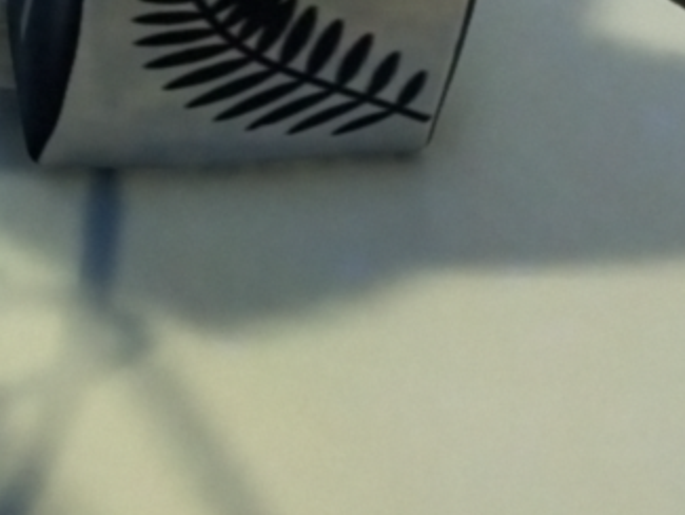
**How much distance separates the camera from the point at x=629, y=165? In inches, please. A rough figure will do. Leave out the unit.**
37

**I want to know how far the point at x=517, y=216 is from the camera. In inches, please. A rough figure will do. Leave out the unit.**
37

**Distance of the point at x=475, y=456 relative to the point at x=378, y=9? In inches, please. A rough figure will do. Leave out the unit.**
4

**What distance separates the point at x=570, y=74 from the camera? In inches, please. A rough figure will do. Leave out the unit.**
38

